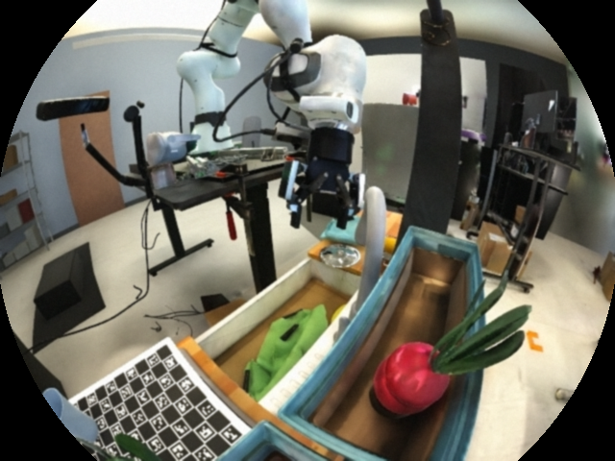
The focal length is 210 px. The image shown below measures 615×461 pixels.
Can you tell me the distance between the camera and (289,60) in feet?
0.887

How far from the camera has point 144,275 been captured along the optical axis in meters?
1.265

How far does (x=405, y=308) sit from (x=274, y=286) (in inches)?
10.93

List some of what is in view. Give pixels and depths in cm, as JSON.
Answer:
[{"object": "gray faucet", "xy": [374, 215], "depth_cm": 20.5}, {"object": "silver pot lid", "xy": [338, 259], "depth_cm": 48.2}, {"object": "red radish", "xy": [417, 384], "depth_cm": 8.9}]

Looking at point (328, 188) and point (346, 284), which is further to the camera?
point (346, 284)

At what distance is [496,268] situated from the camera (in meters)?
1.199

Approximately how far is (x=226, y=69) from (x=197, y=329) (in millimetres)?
1161

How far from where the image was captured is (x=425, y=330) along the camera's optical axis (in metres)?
0.181

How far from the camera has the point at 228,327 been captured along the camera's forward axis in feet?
1.110

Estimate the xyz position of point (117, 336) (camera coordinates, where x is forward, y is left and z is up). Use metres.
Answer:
(0.752, 1.050, -0.587)

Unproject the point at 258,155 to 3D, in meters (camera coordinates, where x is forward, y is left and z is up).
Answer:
(0.737, 0.180, 0.275)

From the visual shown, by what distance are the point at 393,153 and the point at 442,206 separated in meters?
0.872

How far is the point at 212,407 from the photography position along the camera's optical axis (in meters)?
0.158

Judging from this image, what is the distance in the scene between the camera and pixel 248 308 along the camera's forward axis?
14.67 inches

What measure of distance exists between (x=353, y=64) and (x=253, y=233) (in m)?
0.544

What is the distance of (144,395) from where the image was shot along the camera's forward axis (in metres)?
0.145

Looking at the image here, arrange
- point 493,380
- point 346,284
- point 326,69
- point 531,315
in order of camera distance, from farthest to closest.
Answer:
point 531,315 > point 493,380 > point 346,284 > point 326,69
